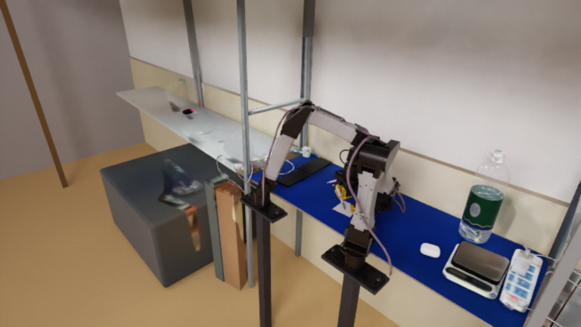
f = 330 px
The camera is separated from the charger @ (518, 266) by 0.97 metres.
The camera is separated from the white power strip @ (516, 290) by 0.93 metres.
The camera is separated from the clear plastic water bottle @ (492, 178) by 1.04 metres.
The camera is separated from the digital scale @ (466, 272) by 1.01 metres.
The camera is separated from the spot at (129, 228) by 2.07 metres.
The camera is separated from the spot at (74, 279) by 1.95 metres.
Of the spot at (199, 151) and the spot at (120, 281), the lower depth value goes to the spot at (120, 281).
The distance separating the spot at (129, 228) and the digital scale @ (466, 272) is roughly 1.89 metres.
